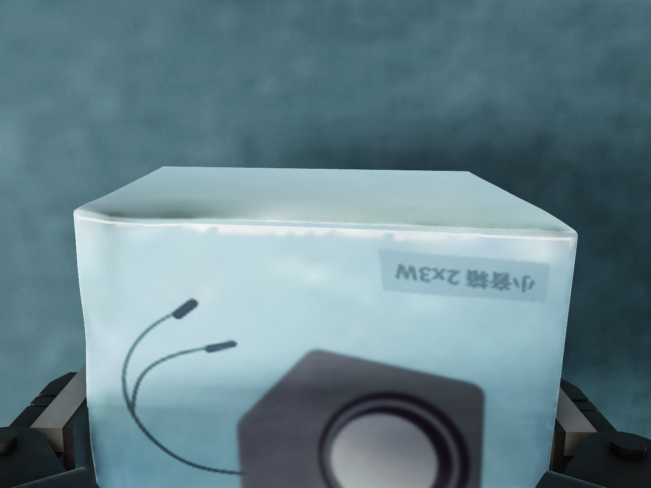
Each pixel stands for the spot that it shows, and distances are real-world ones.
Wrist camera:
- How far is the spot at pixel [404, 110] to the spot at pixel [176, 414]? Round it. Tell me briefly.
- It's about 15 cm.
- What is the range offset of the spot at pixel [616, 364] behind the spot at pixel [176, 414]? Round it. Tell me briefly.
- 14 cm behind.
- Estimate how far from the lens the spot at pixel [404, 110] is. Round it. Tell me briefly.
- Somewhere near 24 cm.
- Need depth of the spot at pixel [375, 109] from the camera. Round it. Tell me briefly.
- Somewhere near 24 cm.
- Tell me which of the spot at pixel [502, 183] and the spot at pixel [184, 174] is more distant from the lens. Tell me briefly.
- The more distant is the spot at pixel [502, 183].
